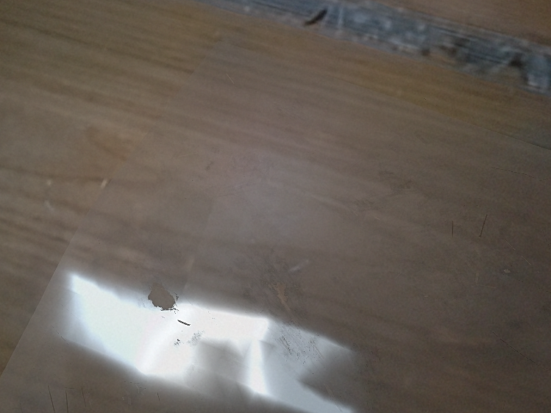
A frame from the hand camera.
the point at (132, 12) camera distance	17cm
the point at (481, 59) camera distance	16cm
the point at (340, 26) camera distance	16cm
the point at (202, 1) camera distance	17cm
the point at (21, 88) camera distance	16cm
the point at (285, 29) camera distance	16cm
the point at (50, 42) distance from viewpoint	17cm
